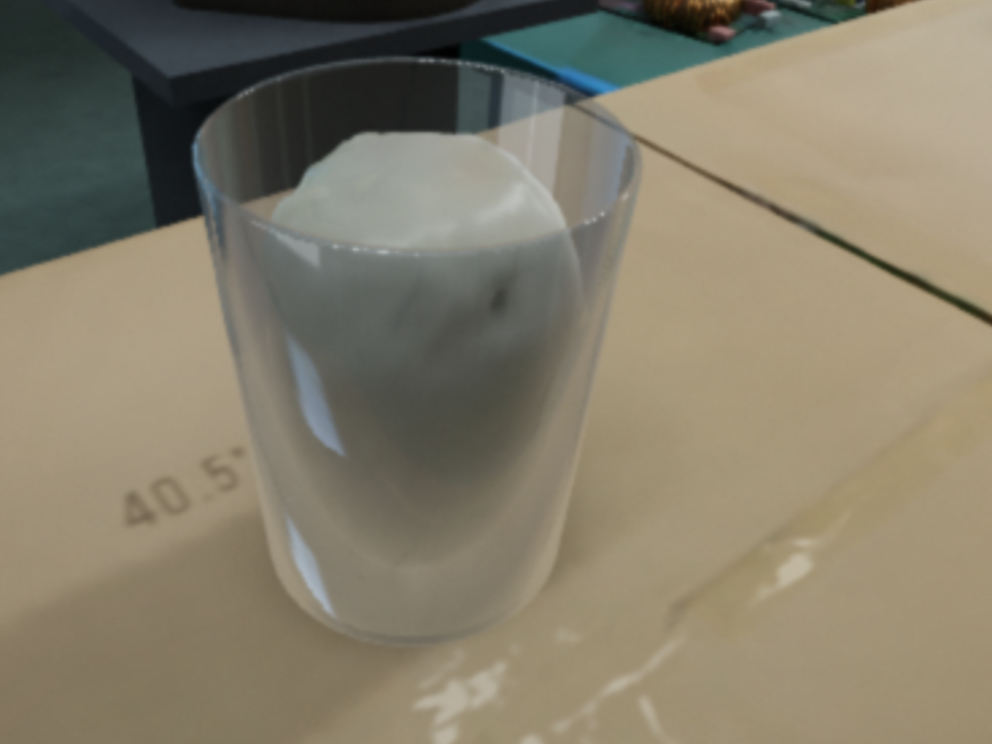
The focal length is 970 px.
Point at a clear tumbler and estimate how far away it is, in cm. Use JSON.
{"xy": [421, 489], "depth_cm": 15.8}
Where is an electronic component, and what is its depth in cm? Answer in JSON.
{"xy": [702, 20], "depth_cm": 85.0}
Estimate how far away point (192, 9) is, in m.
0.429
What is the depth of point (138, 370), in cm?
25.1
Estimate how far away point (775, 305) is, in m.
0.293
